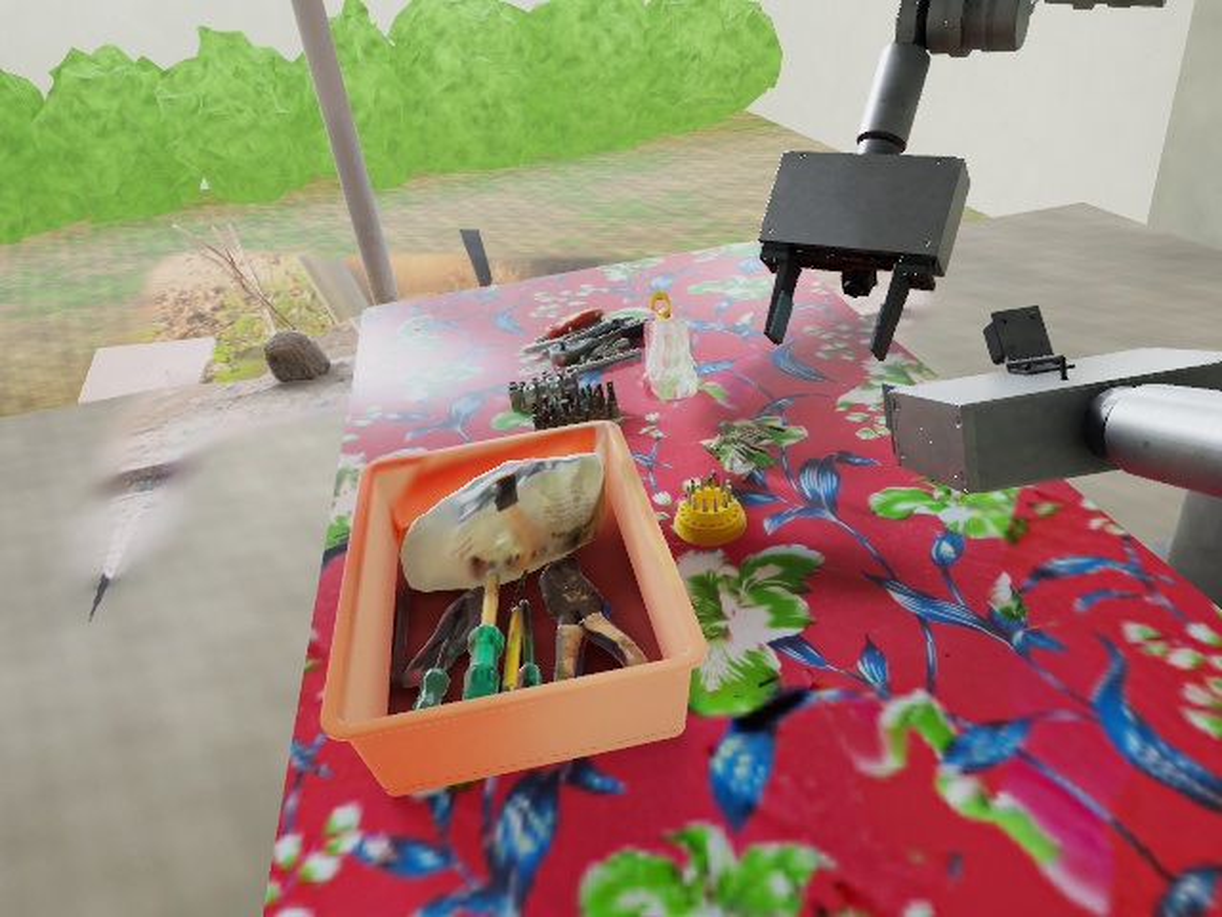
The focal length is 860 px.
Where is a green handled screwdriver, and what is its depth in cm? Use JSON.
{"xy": [482, 673], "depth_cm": 52.5}
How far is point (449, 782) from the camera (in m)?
0.489
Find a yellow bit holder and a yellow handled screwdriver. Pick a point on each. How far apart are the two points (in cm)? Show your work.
Yellow bit holder: pixel (699, 509), depth ≈ 66.2 cm
Yellow handled screwdriver: pixel (510, 661), depth ≈ 54.6 cm
Gap across the image ≈ 15.9 cm
Depth gap = 66.2 − 54.6 = 11.6 cm
Straight-line distance = √(gap across the image² + depth gap²) = √(15.9² + 11.6²) = 19.7 cm
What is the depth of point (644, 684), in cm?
47.1
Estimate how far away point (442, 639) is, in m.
0.575
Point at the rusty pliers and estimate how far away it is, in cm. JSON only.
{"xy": [577, 608], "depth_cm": 57.2}
